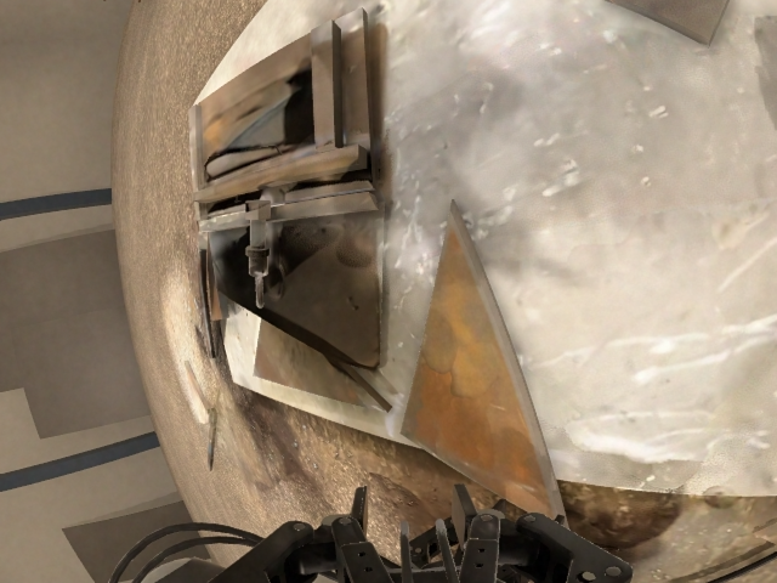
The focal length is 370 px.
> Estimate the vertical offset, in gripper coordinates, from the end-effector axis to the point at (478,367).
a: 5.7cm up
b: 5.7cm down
a: 5.7cm up
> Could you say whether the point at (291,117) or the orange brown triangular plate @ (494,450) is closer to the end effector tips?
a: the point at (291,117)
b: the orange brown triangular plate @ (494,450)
b: the orange brown triangular plate @ (494,450)
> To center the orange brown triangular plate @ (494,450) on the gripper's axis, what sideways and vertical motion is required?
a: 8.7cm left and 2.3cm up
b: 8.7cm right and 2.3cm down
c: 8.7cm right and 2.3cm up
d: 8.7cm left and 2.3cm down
b: 8.7cm right and 2.3cm down
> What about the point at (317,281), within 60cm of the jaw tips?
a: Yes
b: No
a: Yes
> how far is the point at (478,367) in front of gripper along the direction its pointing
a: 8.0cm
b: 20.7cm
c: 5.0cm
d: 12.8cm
d: 12.8cm
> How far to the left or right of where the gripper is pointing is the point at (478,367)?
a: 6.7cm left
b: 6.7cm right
b: 6.7cm right
